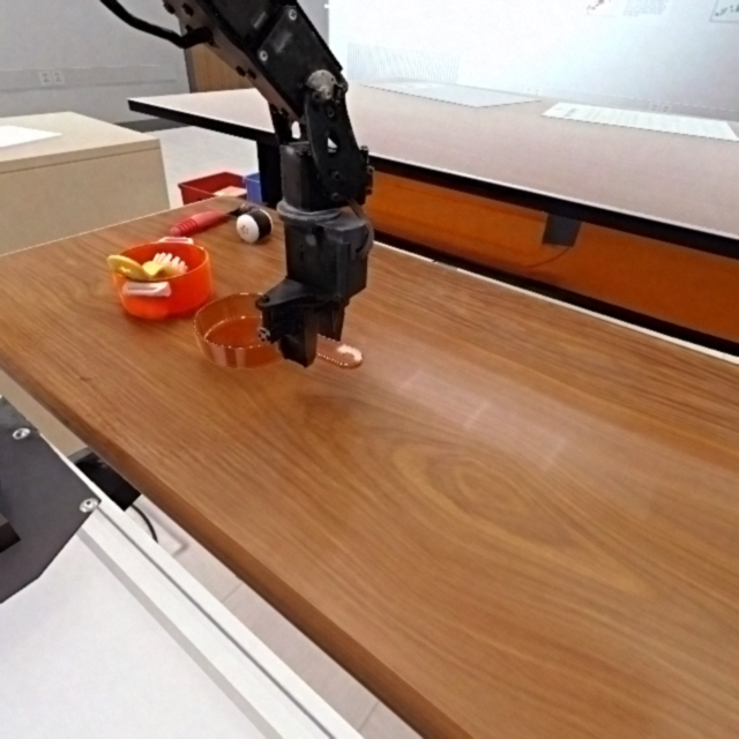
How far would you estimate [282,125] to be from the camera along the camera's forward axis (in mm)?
268

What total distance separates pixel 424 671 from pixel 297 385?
0.213 metres

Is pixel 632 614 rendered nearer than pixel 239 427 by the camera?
Yes

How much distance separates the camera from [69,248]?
53.5 centimetres

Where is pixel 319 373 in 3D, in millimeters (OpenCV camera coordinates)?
(-40, 3, 374)

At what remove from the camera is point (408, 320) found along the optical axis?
0.447 meters

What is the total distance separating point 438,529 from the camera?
0.871 ft

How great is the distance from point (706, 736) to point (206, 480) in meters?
0.270

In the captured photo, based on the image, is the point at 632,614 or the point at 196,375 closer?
the point at 632,614

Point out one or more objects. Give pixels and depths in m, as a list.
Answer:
- yellow brush (158, 271): 0.430 m
- red handled fork (200, 221): 0.590 m

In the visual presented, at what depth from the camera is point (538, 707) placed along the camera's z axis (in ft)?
0.652

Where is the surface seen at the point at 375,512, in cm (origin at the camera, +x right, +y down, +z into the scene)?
(0.4, 8.4, 27.3)

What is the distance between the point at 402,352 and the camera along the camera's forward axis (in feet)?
1.323

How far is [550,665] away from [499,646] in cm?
2.3

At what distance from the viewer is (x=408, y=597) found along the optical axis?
0.766ft

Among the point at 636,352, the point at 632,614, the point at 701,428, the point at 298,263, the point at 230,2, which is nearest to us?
the point at 230,2

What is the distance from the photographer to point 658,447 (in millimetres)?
327
